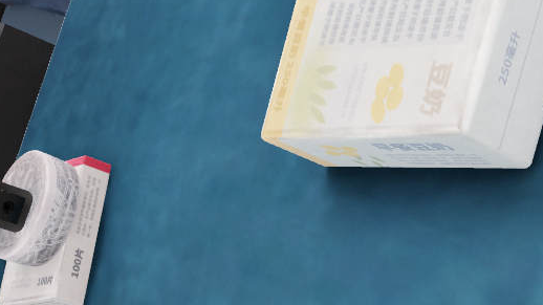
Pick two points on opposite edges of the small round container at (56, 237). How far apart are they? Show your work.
Actual size ~ 5.8 cm
Edge pixels: (37, 267), (73, 166)
Apparent size = sqrt((73 - 37)**2 + (267 - 166)**2) = 107 px
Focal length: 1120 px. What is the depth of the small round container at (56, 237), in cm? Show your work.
Distance = focal length * actual size / apparent size = 1120 * 5.8 / 107 = 60.7 cm
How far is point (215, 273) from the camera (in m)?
0.53
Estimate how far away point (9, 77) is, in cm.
84.5
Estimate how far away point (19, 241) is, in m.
0.60
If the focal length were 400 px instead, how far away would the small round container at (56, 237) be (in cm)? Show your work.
Distance = focal length * actual size / apparent size = 400 * 5.8 / 107 = 21.7 cm
